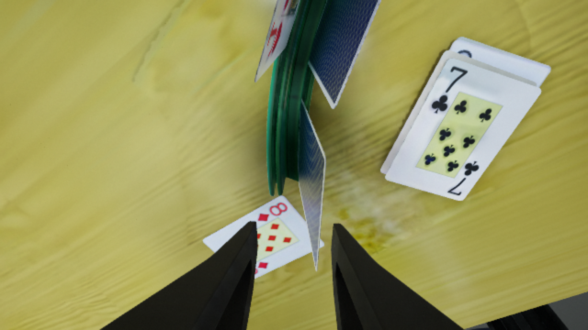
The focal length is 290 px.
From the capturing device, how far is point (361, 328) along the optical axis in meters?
0.092

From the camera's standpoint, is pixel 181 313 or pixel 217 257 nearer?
pixel 181 313

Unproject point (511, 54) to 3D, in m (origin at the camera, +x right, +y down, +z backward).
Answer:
(0.128, -0.065, -0.172)

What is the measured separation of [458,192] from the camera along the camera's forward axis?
0.212 m

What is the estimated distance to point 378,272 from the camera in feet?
0.243

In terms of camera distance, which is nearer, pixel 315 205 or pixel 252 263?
pixel 252 263

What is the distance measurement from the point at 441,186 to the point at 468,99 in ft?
0.209

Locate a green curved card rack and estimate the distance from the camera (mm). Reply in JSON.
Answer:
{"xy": [284, 158], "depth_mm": 188}

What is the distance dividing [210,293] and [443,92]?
0.569ft

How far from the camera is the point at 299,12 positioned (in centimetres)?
13.0

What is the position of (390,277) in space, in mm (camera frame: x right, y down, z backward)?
(24, 28, -72)

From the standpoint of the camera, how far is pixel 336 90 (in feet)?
0.335

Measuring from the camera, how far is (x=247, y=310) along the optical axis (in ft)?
0.330

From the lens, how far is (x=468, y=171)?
0.203 meters

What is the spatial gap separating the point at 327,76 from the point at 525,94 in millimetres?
139

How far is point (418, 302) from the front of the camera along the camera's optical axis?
6.1cm

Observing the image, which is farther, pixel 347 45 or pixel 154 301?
pixel 347 45

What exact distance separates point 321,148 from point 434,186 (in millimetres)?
130
